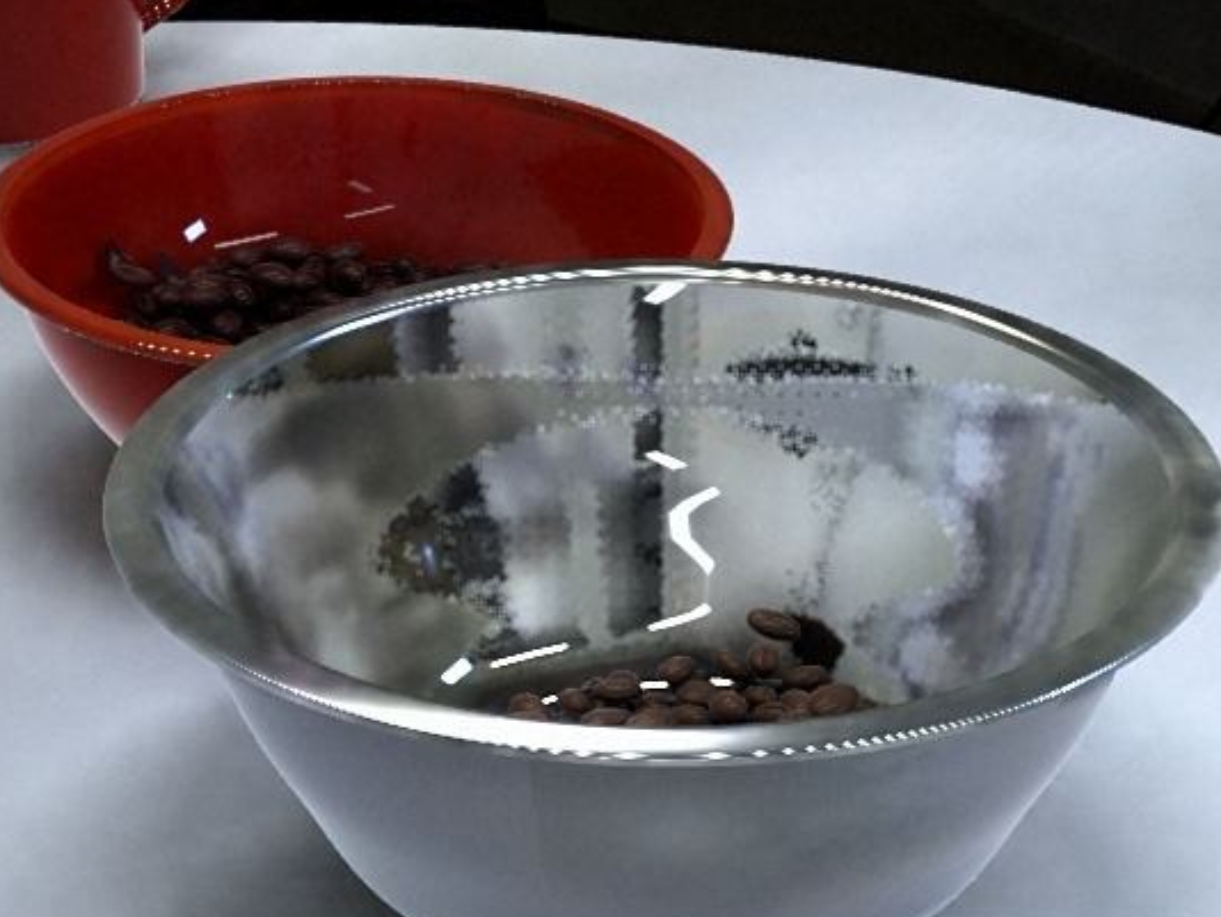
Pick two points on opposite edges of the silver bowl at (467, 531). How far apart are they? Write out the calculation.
Physical span ≈ 17.0 cm
Edge pixels: (162, 624), (1179, 624)
Span in the image = 1179 − 162 = 1017 px
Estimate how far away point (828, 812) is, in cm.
69.9
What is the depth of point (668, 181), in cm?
94.7
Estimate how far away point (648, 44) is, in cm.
116.7
